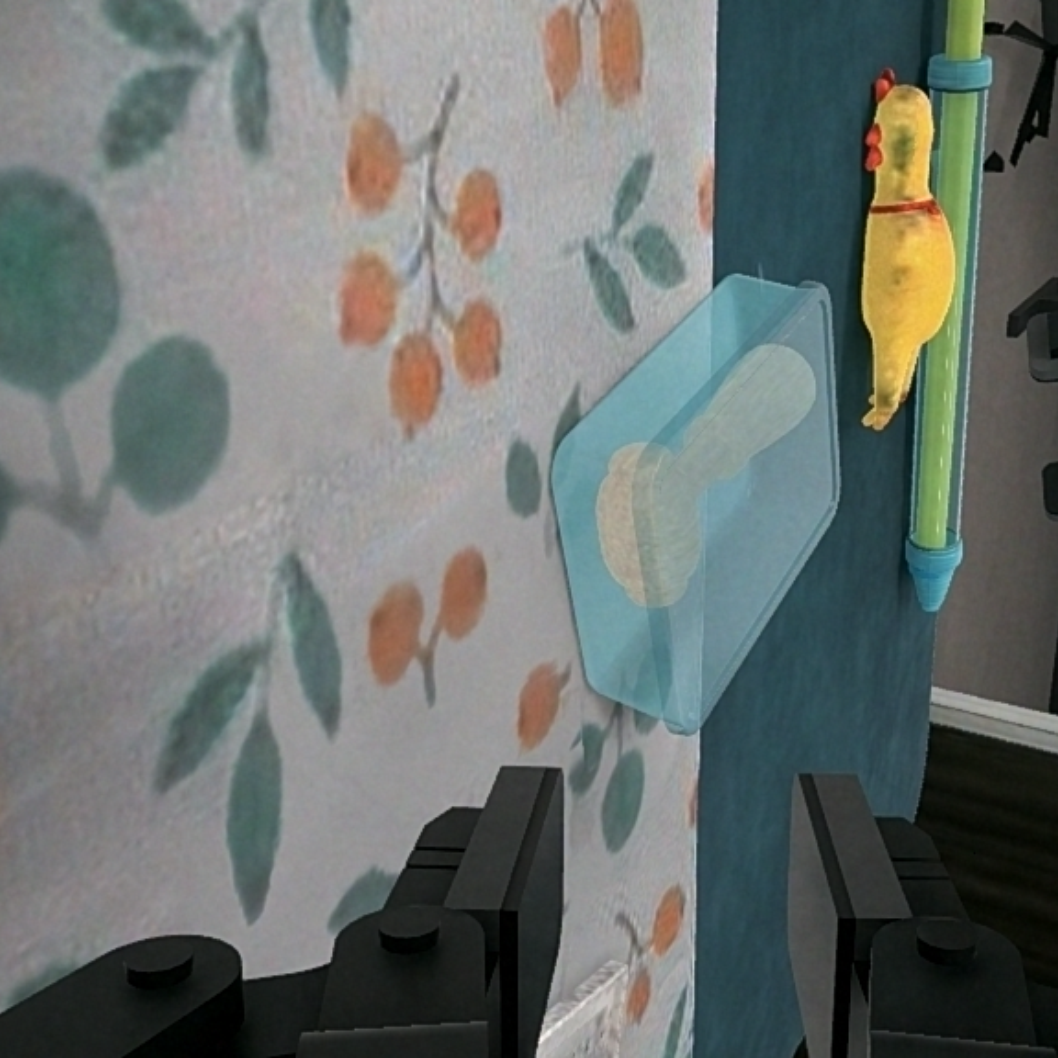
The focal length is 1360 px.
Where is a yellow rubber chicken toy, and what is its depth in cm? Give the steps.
Position in the image: (913, 256)
Endpoints: (904, 400), (914, 86)
Apparent size = √((914 - 904)² + (400 - 86)²) = 314 px
True size ≈ 14.3 cm
Depth = focal length · true size / apparent size = 1360 · 14.3 / 314 = 61.9 cm
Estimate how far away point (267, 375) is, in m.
0.281
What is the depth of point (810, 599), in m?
0.642
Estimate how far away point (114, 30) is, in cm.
23.3
